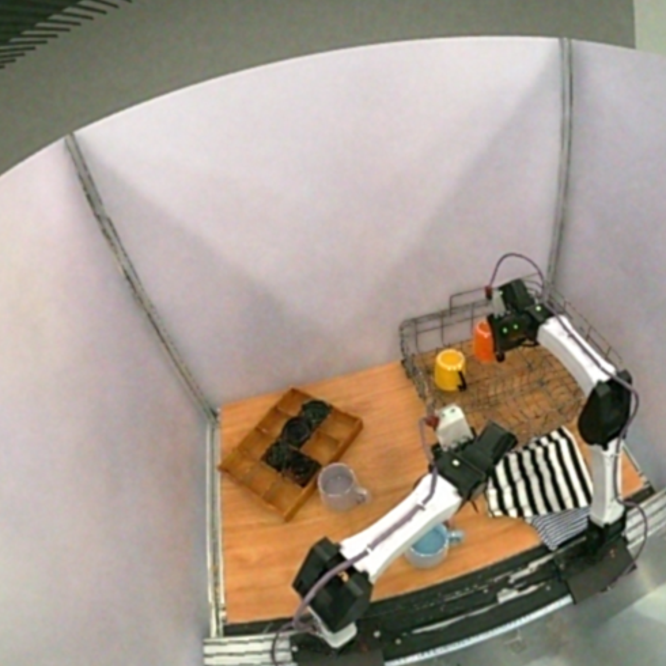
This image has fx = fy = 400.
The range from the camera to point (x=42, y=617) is 332 mm.
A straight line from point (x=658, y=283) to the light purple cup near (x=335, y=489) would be 951 mm long.
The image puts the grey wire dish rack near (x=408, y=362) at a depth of 1168 mm.
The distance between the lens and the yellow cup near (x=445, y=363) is 1077 mm.
